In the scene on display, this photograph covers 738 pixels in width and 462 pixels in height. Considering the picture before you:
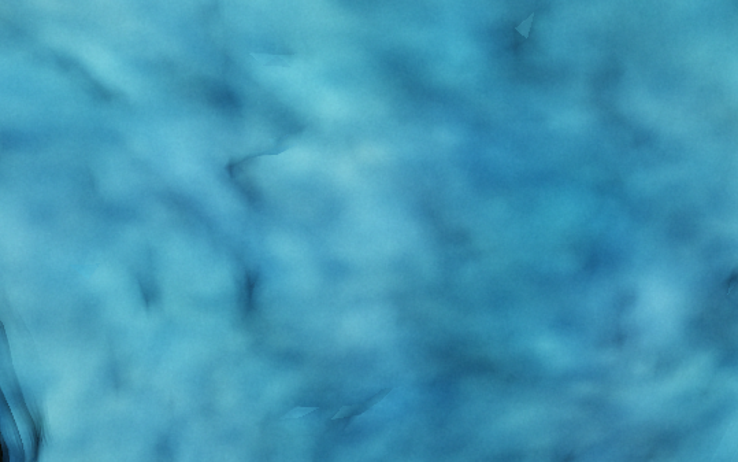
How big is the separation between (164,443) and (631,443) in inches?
1.41

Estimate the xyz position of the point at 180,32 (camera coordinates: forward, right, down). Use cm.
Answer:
(6.4, -1.1, -1.2)

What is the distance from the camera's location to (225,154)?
0.223 ft

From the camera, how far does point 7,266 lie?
0.069m

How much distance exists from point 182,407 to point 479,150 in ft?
0.098

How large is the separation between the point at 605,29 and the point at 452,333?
2.5 cm

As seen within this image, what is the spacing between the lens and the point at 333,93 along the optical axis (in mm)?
67

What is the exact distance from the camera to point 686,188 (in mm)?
70

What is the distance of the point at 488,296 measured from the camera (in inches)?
2.95

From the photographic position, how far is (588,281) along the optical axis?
74 mm

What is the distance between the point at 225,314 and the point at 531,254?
0.072ft

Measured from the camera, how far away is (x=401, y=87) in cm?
6.7

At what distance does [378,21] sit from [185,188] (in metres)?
0.016

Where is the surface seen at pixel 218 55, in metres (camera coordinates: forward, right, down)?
(0.065, -0.009, -0.011)

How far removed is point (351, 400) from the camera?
8.1 cm

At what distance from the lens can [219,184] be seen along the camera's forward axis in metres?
0.069

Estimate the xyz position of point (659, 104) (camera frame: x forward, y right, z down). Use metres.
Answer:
(0.066, 0.018, -0.008)
